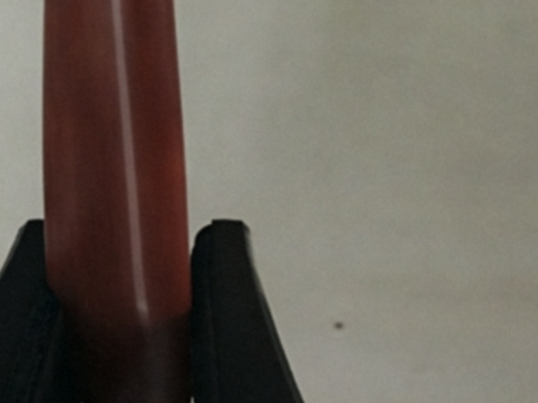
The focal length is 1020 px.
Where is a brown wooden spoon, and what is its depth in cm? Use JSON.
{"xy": [112, 122], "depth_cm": 9.3}
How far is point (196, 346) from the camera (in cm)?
10.0
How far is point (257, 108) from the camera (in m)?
0.197
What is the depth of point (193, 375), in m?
0.097
